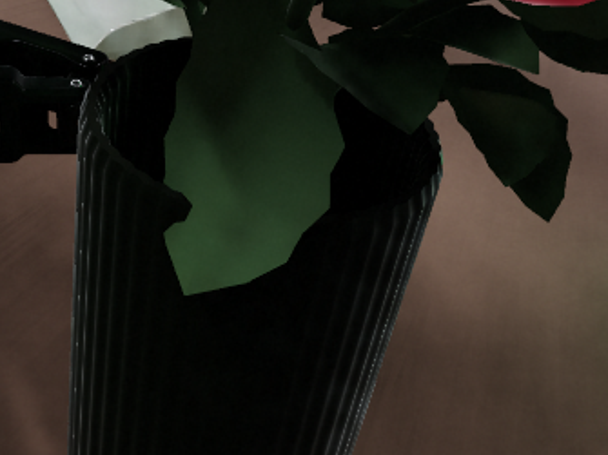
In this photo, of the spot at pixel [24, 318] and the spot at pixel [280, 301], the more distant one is the spot at pixel [24, 318].
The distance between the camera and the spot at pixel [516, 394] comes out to 463 mm.
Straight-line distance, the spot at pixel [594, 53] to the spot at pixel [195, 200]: 93 mm.
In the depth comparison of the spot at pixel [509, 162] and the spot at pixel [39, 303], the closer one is the spot at pixel [509, 162].
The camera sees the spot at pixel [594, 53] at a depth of 210 mm.
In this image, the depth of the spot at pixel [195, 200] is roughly 205 mm.
